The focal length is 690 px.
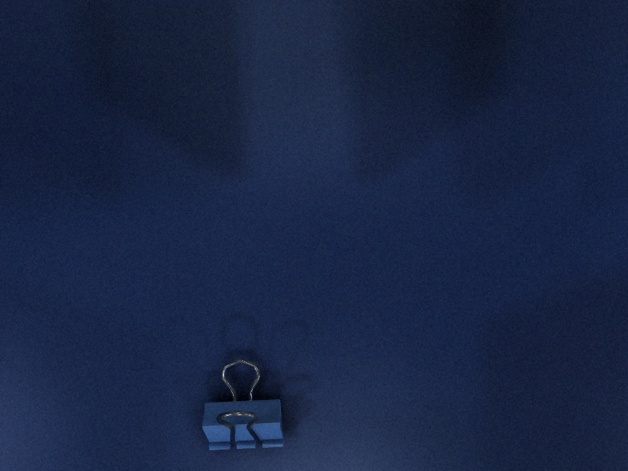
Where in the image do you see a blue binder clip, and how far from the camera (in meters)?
(216, 425), 0.128 meters

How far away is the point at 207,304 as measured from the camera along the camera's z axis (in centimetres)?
12.8

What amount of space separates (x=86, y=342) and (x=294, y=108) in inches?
2.35

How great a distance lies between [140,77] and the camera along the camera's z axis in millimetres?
115

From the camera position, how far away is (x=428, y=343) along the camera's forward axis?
0.432 feet

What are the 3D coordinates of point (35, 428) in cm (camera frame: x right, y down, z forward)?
(-5.5, 3.8, 13.6)

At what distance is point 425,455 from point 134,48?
0.096m

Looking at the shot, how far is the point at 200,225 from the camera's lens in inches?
4.86

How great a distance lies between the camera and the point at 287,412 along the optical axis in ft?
0.446

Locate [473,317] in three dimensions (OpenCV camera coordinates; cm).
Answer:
(3.0, 1.6, 13.0)

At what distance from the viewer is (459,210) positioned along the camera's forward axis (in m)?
0.123

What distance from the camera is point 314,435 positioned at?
0.138 metres

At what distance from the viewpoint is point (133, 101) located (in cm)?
11.6

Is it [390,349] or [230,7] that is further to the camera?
[390,349]

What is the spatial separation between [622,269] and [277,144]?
0.223 ft
